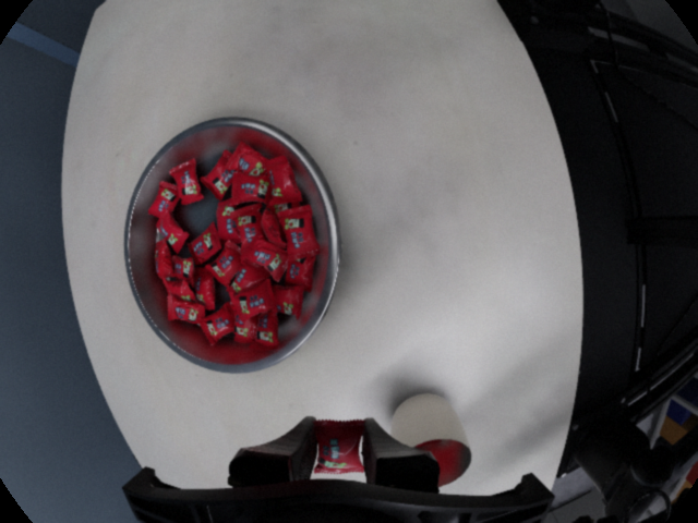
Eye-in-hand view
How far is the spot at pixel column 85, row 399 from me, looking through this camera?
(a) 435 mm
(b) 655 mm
(a)
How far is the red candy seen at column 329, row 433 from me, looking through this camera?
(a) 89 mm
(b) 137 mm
(b)
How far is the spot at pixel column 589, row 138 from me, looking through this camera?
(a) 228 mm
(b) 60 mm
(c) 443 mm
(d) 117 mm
(a)
